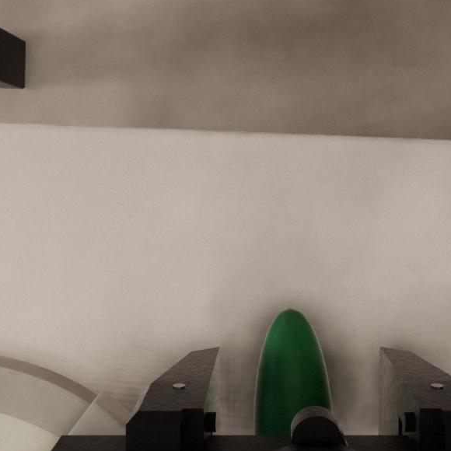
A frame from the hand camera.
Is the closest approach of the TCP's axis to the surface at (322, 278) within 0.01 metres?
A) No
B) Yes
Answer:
A) No
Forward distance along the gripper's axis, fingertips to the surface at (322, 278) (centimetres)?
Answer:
0.8 centimetres
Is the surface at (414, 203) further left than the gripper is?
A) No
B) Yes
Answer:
A) No
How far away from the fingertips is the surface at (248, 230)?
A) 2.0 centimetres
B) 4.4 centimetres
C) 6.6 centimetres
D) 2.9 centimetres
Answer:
B) 4.4 centimetres
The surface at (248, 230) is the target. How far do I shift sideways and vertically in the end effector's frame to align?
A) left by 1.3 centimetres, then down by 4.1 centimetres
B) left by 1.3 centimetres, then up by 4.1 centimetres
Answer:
B) left by 1.3 centimetres, then up by 4.1 centimetres
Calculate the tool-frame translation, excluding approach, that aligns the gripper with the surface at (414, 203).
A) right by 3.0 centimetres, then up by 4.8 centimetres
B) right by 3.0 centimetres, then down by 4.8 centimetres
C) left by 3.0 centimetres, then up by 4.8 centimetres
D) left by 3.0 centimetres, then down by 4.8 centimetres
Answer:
A) right by 3.0 centimetres, then up by 4.8 centimetres
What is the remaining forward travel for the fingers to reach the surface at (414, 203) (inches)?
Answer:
0.3 inches
